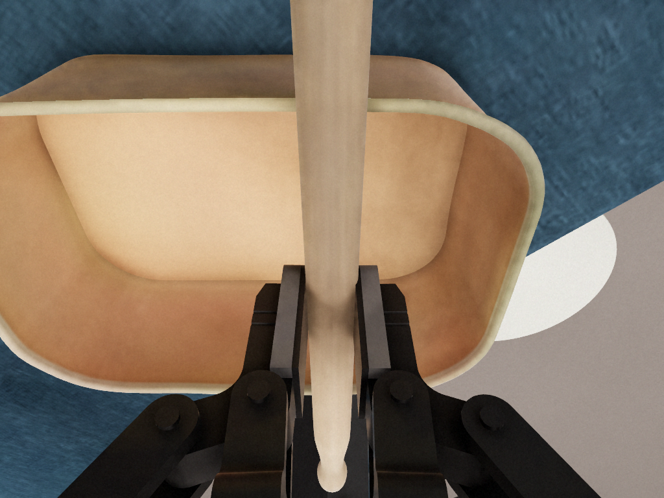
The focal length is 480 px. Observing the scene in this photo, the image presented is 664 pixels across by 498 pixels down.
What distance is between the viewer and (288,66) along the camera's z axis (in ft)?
0.46

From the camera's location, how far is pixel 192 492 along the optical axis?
0.351 ft

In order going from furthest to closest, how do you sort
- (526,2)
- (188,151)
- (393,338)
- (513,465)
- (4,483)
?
1. (4,483)
2. (188,151)
3. (526,2)
4. (393,338)
5. (513,465)

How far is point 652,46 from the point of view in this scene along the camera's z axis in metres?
0.15

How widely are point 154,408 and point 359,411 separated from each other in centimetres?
5.0

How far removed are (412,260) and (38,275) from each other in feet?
0.47

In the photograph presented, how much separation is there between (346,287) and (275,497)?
56 mm

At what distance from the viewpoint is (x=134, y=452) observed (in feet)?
0.31

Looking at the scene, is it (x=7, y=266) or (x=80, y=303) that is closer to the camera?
(x=7, y=266)

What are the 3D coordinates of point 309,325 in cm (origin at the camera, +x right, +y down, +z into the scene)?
(-0.7, 2.3, 14.2)

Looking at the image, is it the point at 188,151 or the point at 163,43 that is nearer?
the point at 163,43

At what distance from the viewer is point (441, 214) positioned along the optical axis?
0.625ft

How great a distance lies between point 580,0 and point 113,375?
203 millimetres

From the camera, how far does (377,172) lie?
0.18 meters

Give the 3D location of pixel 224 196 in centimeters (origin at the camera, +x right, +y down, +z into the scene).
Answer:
(-4.1, -2.0, 18.5)

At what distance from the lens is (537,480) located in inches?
3.53

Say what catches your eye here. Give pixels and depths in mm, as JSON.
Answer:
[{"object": "wooden drumstick", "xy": [329, 91], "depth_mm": 90}]

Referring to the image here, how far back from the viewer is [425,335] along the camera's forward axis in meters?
0.19
